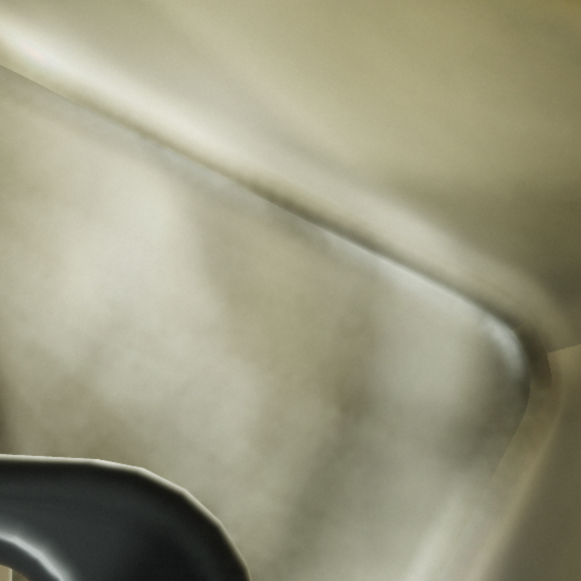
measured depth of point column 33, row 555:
3.0 inches
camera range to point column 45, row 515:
3.1 inches
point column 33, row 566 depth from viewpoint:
3.0 inches
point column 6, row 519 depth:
3.0 inches
